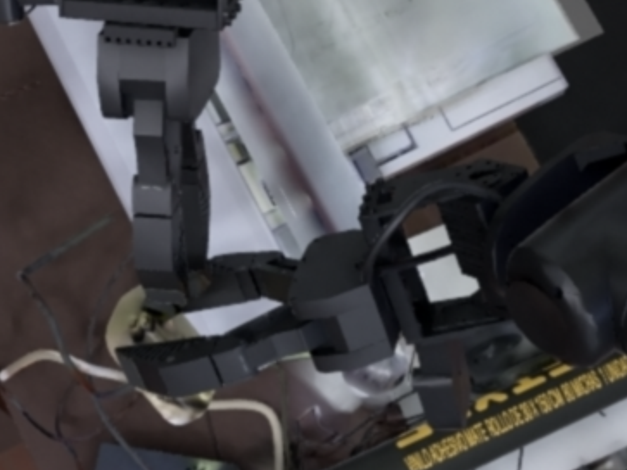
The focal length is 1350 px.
Camera-to-point (101, 341) range, in m?
1.106 metres
the depth at point (327, 258), in m?
0.850 metres
What's the 3D distance point (581, 99) to point (251, 144), in m?
0.740 metres
From point (327, 258), how far is point (289, 142), in m?
0.199 metres
Point (354, 128) or point (581, 99): which one is nearer the camera?
point (354, 128)
Point (251, 144) is how far from the camera, in m?
1.025 metres
please estimate depth for point (289, 142)
Give it in m.
1.028 metres
